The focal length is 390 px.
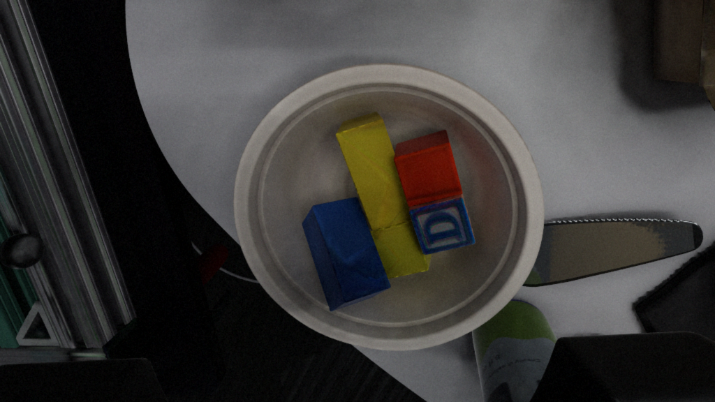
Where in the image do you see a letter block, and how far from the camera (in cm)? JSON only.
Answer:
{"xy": [447, 222], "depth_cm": 20.8}

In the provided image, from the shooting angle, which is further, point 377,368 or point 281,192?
point 377,368

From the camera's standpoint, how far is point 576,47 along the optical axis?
207 mm

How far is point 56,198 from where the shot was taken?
9.93 inches

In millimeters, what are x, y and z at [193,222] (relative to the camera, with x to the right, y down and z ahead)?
(-486, 63, 1158)

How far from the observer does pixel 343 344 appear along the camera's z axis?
4.066 feet

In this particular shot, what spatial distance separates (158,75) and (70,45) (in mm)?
59

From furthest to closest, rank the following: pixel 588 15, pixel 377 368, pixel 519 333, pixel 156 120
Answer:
pixel 377 368 → pixel 156 120 → pixel 519 333 → pixel 588 15

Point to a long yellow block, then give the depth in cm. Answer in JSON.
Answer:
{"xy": [380, 203], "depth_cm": 22.1}

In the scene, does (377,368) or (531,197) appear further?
(377,368)

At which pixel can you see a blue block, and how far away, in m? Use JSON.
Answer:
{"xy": [339, 242], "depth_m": 0.219}

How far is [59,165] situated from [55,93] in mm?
47

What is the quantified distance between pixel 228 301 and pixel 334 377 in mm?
914

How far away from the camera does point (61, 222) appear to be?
25.6cm

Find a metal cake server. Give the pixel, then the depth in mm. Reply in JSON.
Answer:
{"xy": [581, 255], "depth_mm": 240}

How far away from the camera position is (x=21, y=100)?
233mm

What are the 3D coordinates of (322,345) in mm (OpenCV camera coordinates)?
(-113, 463, 1253)

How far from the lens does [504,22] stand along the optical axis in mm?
208

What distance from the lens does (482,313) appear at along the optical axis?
20.5cm

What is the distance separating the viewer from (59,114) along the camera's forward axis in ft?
0.841

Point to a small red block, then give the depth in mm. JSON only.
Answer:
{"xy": [424, 162], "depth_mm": 200}

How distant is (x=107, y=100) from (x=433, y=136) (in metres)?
0.212
